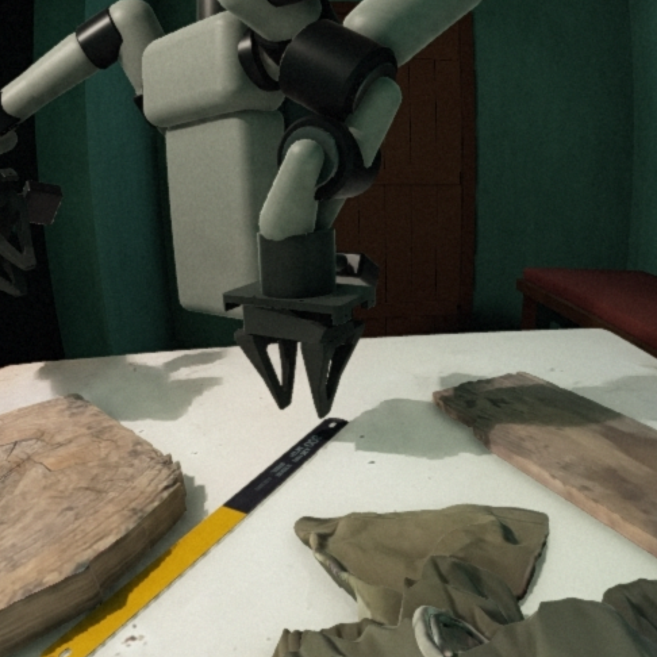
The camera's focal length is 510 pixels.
The z-distance from the camera to the cracked brown wooden board near x=3, y=565 is 0.230 m.
The z-distance from the camera to pixel x=541, y=595 is 0.244 m.
The z-distance from the camera to pixel x=487, y=375 is 0.562 m.
